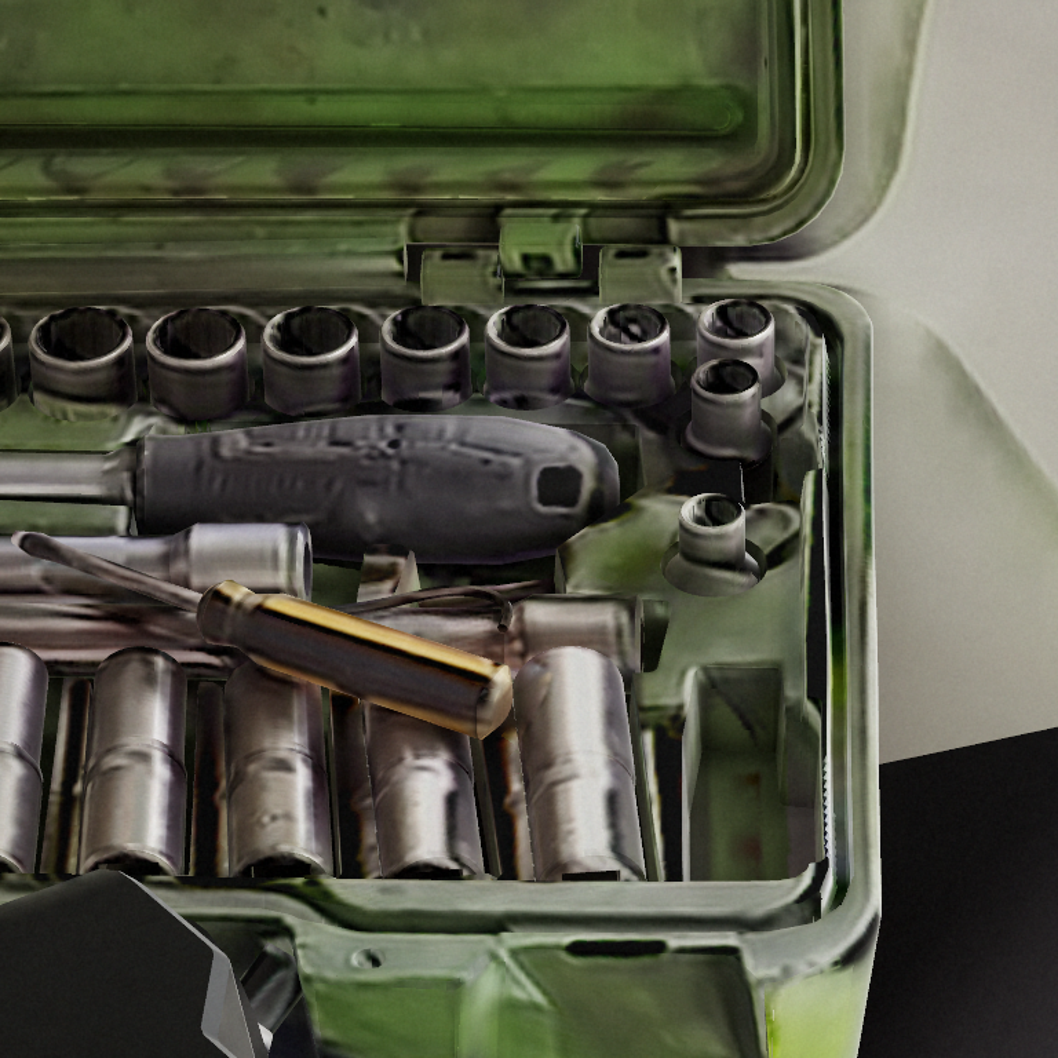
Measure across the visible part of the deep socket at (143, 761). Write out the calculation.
Physical span ≈ 2.1 cm
Edge pixels: (89, 759), (184, 763)
Apparent span = √((184 − 89)² + (763 − 759)²) = 95 px
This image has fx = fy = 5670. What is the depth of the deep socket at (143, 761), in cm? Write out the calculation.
Distance = focal length × physical span ÷ apparent span = 5670 × 2.1 ÷ 95 = 125.3 cm
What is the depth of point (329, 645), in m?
1.259
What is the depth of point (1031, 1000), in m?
1.535
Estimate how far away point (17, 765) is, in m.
1.248
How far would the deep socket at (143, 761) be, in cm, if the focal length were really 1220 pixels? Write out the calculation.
Distance = focal length × physical span ÷ apparent span = 1220 × 2.1 ÷ 95 = 27.0 cm
